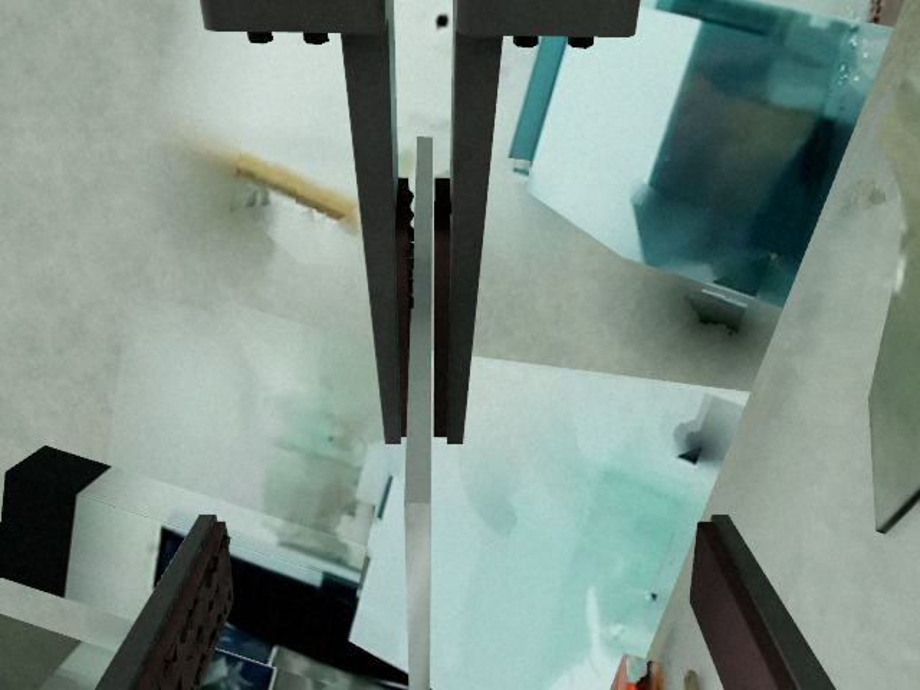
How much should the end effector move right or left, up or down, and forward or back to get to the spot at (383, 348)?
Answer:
left 16 mm, up 42 mm, forward 10 mm
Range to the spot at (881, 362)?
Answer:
approx. 497 mm
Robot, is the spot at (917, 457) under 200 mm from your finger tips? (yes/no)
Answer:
no
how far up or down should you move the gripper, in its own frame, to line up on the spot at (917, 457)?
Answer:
down 93 mm
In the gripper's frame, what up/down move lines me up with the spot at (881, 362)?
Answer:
down 78 mm
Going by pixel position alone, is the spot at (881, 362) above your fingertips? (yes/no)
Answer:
yes
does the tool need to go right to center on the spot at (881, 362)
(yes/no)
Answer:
yes
